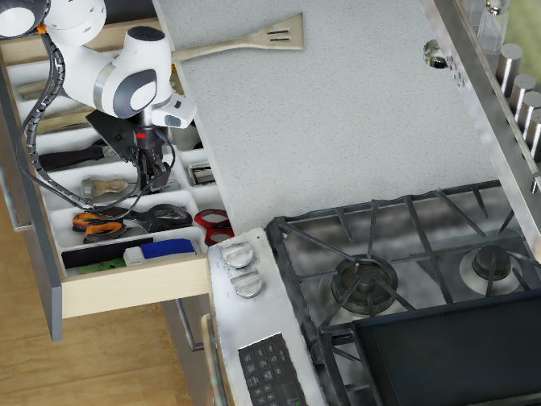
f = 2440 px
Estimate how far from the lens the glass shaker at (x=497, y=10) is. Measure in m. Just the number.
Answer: 3.52
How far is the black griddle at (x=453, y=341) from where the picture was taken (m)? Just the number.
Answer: 4.18
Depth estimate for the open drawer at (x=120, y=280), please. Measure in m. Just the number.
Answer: 4.41
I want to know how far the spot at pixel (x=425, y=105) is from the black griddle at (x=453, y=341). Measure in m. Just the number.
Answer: 0.62
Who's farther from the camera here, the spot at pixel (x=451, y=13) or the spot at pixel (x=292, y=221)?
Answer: spot at pixel (x=292, y=221)
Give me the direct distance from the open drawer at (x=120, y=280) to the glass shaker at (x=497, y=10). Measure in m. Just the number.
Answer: 1.15
